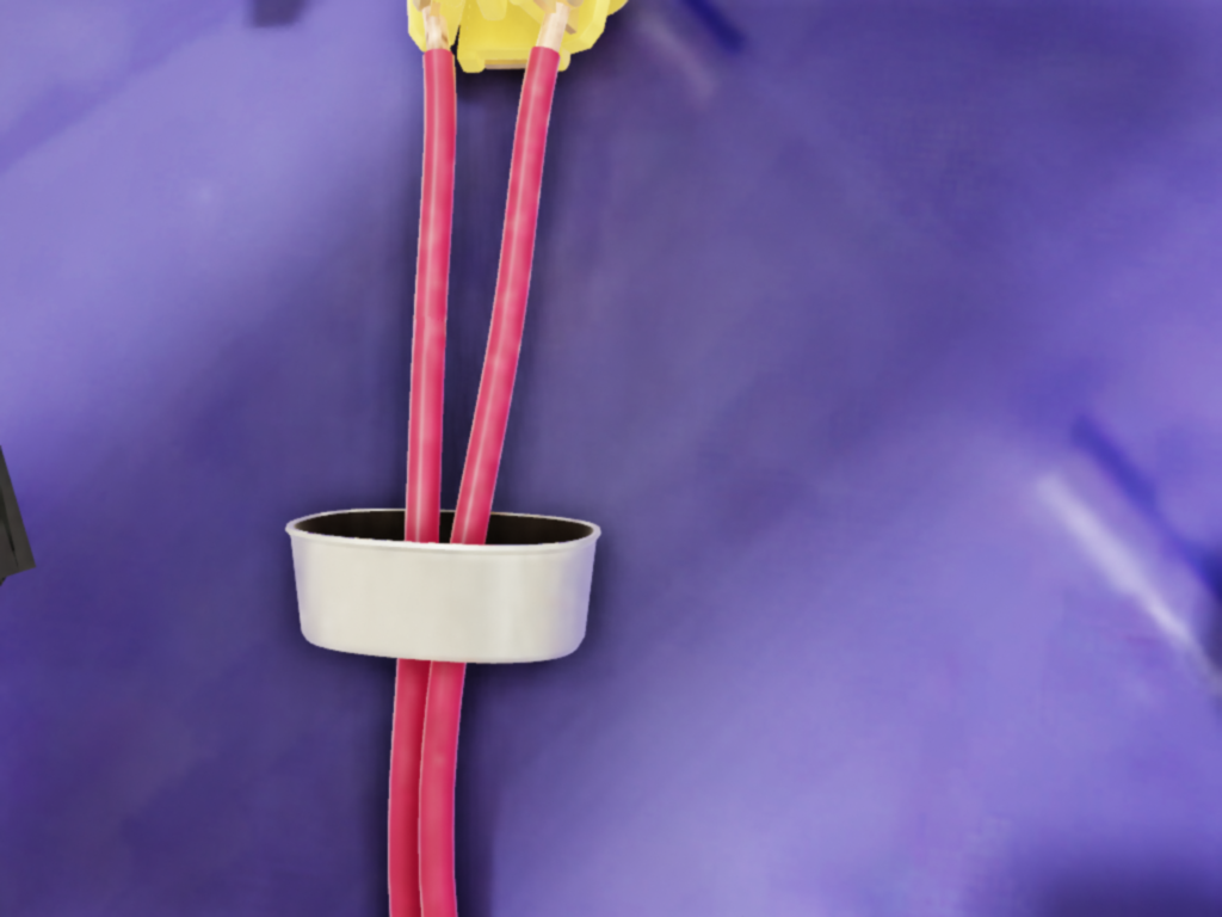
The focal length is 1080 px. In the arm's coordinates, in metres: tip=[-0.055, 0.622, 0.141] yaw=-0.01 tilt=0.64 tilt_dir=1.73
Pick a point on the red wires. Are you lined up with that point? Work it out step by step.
Red wires: pixel (511, 277)
Going straight down, the gripper lands at: (683, 539)
Error right in the image: about -0.018 m
Error up in the image: about 0.030 m
Image right, in the arm's axes = (cos(yaw), sin(yaw)) = (cos(-0.01), sin(-0.01)) = (1.000, -0.010)
Image up, in the arm's axes = (-sin(yaw), cos(yaw)) = (0.010, 1.000)
Move = error right * image right + error up * image up = -0.018 * (1.000, -0.010) + 0.030 * (0.010, 1.000) = (-0.018, 0.030) m
Target = tip + move = (-0.055, 0.622) + (-0.018, 0.030) = (-0.073, 0.652) m
Distance to move = sqrt((-0.018)^2 + 0.030^2) = 0.035 m
Lined up (within 0.02 m)? 0.035 >= 0.02, so no
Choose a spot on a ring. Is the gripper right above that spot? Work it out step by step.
Ring: pixel (520, 561)
Going straight down, the gripper lands at: (683, 539)
Error right in the image: about -0.015 m
Error up in the image: about -0.005 m
Image right, in the arm's axes = (cos(yaw), sin(yaw)) = (cos(-0.01), sin(-0.01)) = (1.000, -0.010)
Image up, in the arm's axes = (-sin(yaw), cos(yaw)) = (0.010, 1.000)
Move = error right * image right + error up * image up = -0.015 * (1.000, -0.010) + (-0.005) * (0.010, 1.000) = (-0.015, -0.005) m
Target = tip + move = (-0.055, 0.622) + (-0.015, -0.005) = (-0.070, 0.617) m
Distance to move = sqrt((-0.015)^2 + (-0.005)^2) = 0.016 m
Lined up (within 0.02 m)? 0.016 < 0.02, so yes
